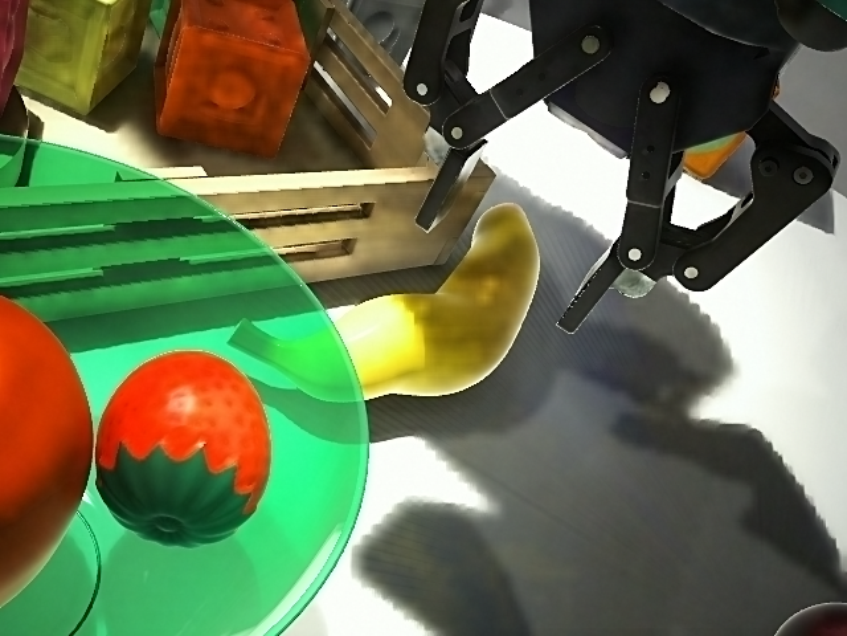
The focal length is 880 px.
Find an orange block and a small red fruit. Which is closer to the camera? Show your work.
Orange block: pixel (221, 70), depth ≈ 36.7 cm
Small red fruit: pixel (151, 461), depth ≈ 19.9 cm
Comparison: 19.9 < 36.7
Answer: small red fruit
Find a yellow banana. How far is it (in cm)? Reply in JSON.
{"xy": [445, 362], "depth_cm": 31.3}
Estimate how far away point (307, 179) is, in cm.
31.8
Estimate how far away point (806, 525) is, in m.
0.385
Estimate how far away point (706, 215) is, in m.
0.572
